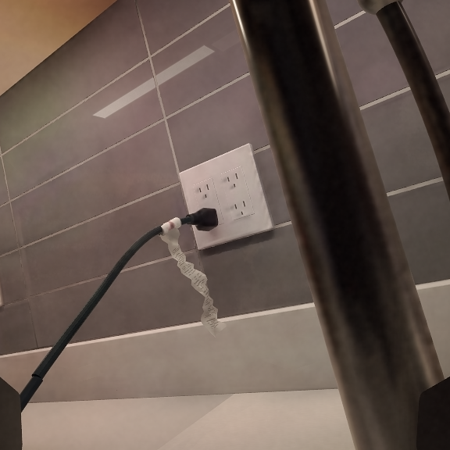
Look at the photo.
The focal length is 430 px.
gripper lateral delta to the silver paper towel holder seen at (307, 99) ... 2.4 centimetres right
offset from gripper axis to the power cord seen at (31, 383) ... 11.6 centimetres left and 10.4 centimetres down
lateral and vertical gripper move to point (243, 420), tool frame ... 6.1 centimetres right and 21.9 centimetres down
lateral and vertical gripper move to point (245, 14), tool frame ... 1.0 centimetres right and 8.9 centimetres up
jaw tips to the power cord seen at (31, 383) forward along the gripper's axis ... 22.0 centimetres
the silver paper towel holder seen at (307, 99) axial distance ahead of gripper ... 3.3 centimetres
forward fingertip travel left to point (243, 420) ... 36.3 centimetres
